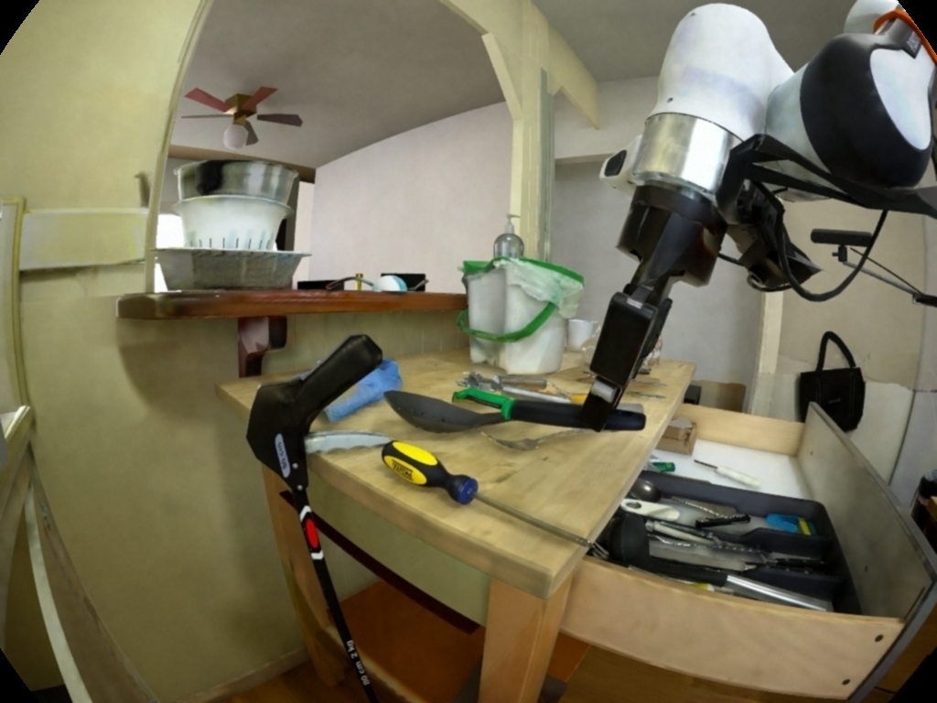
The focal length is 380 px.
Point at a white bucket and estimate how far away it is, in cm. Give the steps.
Location: (533, 311)
Endpoints: (518, 374), (521, 256)
Apparent size = √((521 - 518)² + (374 - 256)²) = 118 px
True size ≈ 23.4 cm
Depth = focal length × true size / apparent size = 380 × 23.4 / 118 = 75.4 cm
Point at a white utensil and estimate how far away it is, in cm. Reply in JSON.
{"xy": [653, 510], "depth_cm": 54.9}
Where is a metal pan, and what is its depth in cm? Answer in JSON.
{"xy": [253, 275], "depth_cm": 51.3}
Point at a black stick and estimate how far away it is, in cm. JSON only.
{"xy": [276, 405], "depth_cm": 32.1}
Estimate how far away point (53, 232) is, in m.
0.326
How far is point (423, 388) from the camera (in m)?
0.642
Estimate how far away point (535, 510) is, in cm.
27.1
